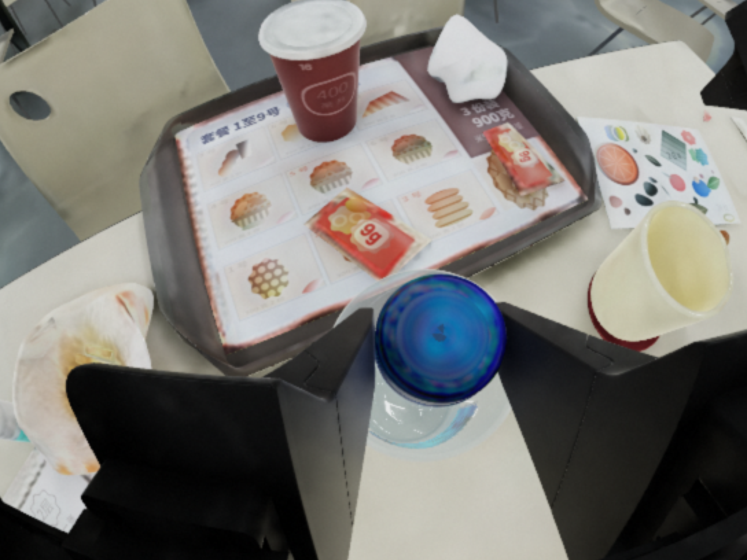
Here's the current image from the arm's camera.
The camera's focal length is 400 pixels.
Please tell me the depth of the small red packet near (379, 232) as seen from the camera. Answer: about 33.6 centimeters
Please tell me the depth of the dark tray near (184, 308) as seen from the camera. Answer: about 30.6 centimeters
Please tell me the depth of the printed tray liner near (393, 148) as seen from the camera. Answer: about 38.5 centimeters
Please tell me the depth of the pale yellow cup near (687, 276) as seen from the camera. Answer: about 27.2 centimeters
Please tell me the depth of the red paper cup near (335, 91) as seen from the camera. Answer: about 32.7 centimeters
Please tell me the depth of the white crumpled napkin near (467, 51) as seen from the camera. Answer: about 40.6 centimeters
